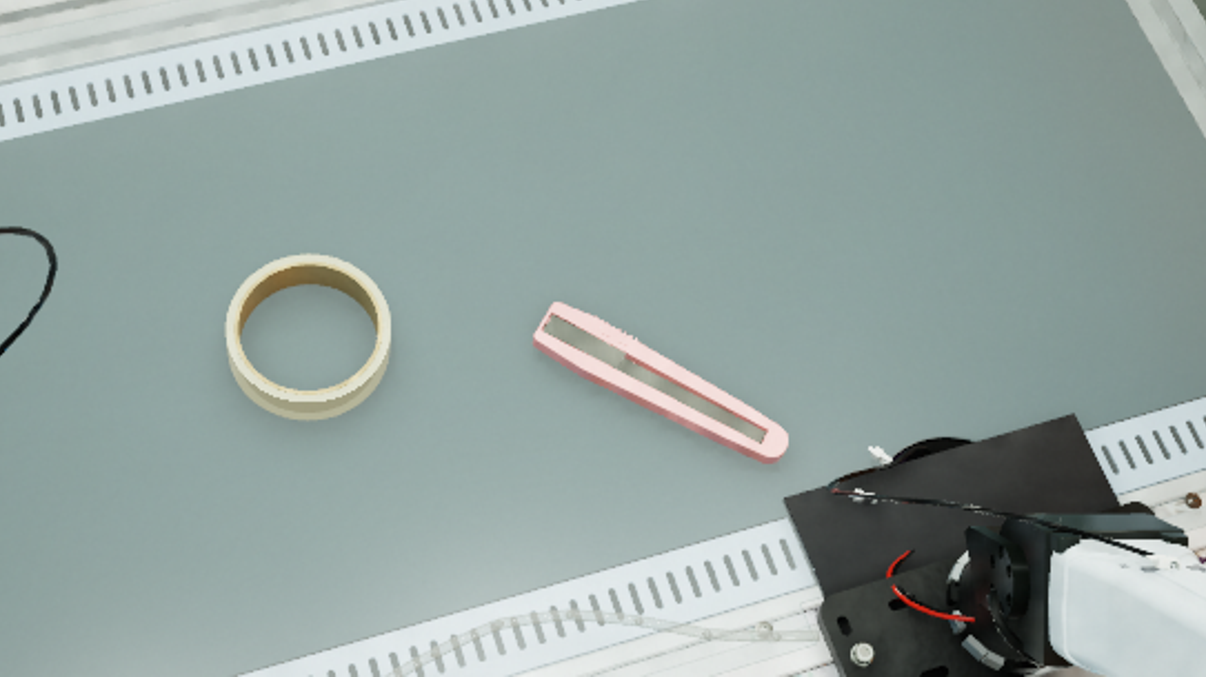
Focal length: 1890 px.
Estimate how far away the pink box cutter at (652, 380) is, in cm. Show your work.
Actual size ≈ 15.1 cm
Endpoints: (542, 321), (783, 451)
Size in pixels = sqrt((783 - 542)^2 + (451 - 321)^2) = 274 px
Depth = focal length * actual size / size in pixels = 1890 * 15.1 / 274 = 104.2 cm
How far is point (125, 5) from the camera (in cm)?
117.2
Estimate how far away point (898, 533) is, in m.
1.03
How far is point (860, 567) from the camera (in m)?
1.02
